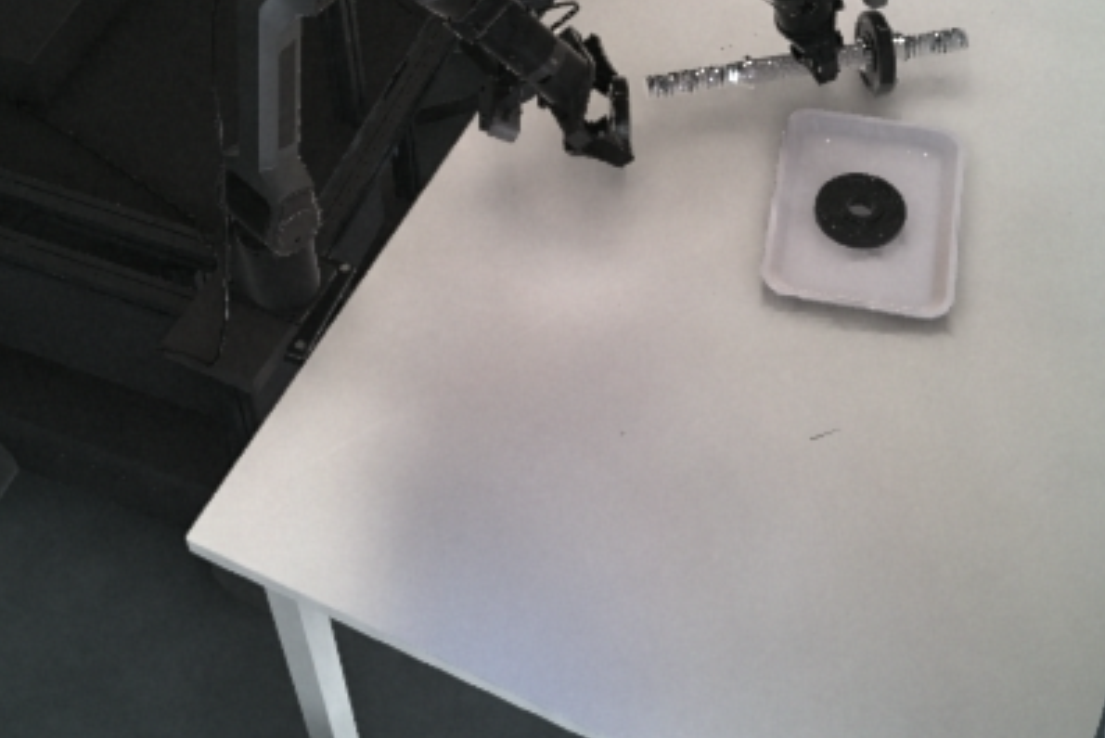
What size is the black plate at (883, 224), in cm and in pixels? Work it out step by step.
Physical span ≈ 9.3 cm
Edge pixels: (816, 199), (904, 222)
Span in the image = √((904 - 816)² + (222 - 199)²) = 91 px
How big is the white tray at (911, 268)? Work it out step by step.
Physical span ≈ 19.4 cm
Edge pixels: (771, 199), (960, 226)
Span in the image = √((960 - 771)² + (226 - 199)²) = 191 px
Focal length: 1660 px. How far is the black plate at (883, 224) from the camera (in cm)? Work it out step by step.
Distance = focal length · physical span / span in the image = 1660 · 9.3 / 91 = 169.6 cm
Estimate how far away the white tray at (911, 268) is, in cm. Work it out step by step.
Distance = focal length · physical span / span in the image = 1660 · 19.4 / 191 = 168.6 cm
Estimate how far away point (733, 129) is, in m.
1.837
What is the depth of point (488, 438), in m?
1.599
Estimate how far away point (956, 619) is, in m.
1.462
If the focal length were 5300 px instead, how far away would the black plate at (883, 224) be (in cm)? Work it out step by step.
Distance = focal length · physical span / span in the image = 5300 · 9.3 / 91 = 541.6 cm
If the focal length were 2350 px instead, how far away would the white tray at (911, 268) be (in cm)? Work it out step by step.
Distance = focal length · physical span / span in the image = 2350 · 19.4 / 191 = 238.7 cm
